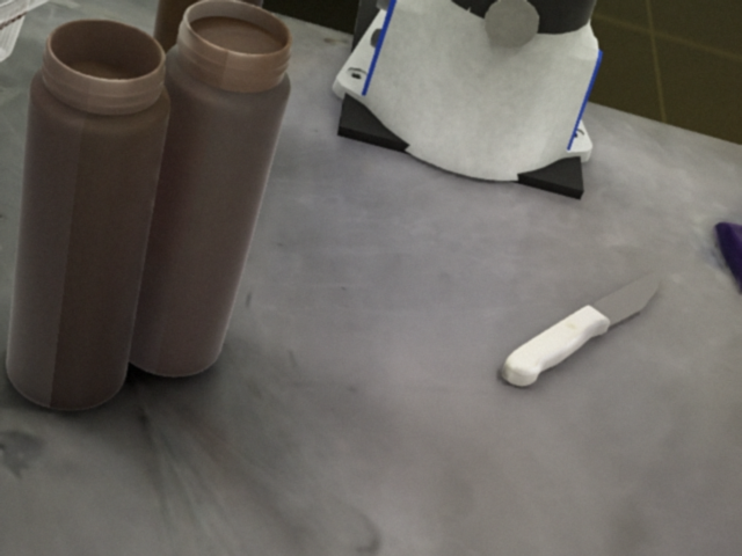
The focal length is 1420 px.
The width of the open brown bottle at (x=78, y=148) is 57 mm.
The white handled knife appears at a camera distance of 780 mm.
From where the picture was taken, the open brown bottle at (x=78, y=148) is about 583 mm away.
